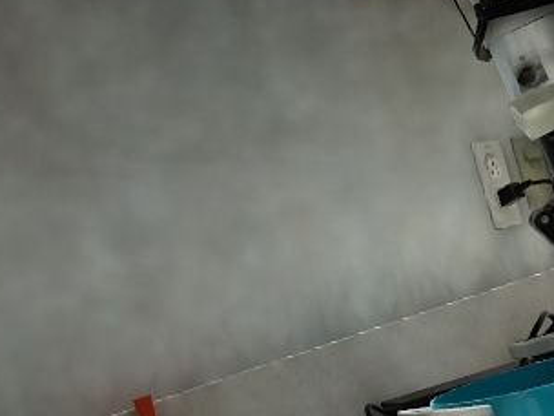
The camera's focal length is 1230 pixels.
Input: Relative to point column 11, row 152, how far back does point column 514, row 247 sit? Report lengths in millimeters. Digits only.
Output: 555
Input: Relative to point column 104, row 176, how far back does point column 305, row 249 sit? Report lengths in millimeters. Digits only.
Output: 176
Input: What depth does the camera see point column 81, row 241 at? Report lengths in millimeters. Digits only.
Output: 1034
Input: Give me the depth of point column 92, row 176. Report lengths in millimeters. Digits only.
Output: 1062
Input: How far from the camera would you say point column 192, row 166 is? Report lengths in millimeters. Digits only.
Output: 1157
